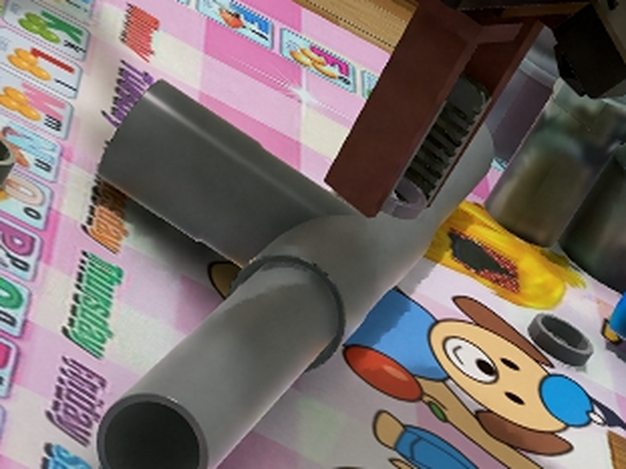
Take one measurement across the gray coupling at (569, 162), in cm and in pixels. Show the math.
True size ~ 3.2 cm
Endpoints: (525, 136), (597, 179)
Size in the image = sqrt((597 - 525)**2 + (179 - 136)**2) = 84 px
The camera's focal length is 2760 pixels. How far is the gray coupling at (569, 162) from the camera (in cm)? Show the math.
Depth = focal length * true size / size in the image = 2760 * 3.2 / 84 = 105.1 cm
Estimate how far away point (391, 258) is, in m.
0.88
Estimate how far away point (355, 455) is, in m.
0.82
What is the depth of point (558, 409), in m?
0.93
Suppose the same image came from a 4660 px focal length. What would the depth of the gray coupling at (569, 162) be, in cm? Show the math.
Depth = focal length * true size / size in the image = 4660 * 3.2 / 84 = 177.5 cm
